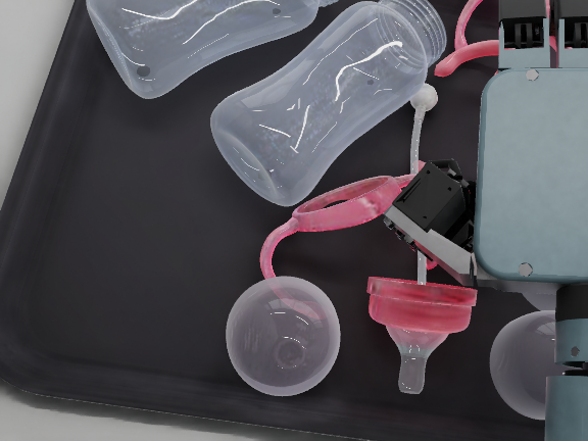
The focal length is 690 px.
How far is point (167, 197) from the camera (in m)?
0.401
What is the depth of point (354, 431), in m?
0.358
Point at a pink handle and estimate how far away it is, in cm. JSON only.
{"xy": [375, 195], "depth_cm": 36.3}
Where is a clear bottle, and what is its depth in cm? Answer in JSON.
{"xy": [337, 91], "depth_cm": 37.4}
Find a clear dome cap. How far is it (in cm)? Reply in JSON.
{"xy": [282, 359], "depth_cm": 32.5}
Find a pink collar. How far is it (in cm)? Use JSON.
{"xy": [401, 301], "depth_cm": 35.0}
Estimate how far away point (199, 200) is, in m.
0.404
